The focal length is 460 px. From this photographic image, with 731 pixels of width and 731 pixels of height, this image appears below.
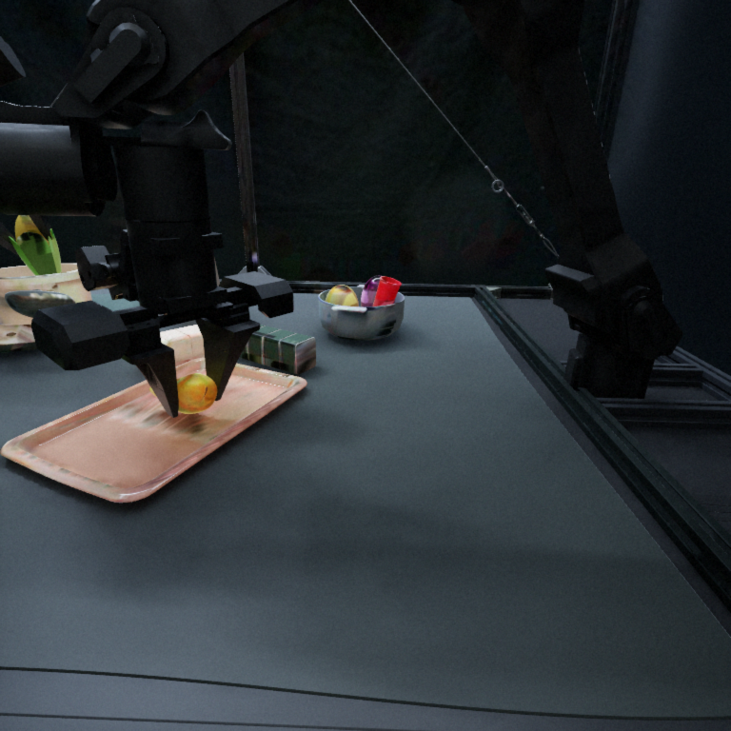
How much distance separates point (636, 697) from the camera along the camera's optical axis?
0.198 metres

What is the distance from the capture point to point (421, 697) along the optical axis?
196 millimetres

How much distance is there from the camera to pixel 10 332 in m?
0.548

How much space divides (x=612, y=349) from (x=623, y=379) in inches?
1.22

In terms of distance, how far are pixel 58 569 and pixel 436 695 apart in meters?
0.210

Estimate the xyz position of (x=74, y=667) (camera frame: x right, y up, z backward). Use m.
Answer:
(-0.129, -0.134, -0.205)

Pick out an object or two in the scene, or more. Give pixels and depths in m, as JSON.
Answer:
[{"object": "pink tray", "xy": [148, 452], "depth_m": 0.362}, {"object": "dark green striped block", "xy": [302, 355], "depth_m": 0.508}, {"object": "red cup", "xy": [389, 289], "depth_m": 0.588}, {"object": "yellow produce", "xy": [200, 398], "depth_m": 0.371}, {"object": "grey bowl", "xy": [381, 323], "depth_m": 0.594}]

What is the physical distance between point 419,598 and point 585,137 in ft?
1.112

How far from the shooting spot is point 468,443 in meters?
0.386

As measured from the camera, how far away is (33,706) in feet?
0.627

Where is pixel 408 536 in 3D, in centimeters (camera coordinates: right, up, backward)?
(2.7, -10.5, -28.4)

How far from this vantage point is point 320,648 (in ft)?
0.708

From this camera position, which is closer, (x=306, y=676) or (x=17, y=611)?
(x=306, y=676)

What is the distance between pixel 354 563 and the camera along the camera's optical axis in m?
0.264

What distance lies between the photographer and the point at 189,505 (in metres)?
0.307

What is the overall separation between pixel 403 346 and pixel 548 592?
38.7 centimetres

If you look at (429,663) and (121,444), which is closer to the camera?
(429,663)

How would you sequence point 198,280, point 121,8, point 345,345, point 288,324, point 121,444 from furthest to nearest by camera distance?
1. point 288,324
2. point 345,345
3. point 121,444
4. point 198,280
5. point 121,8
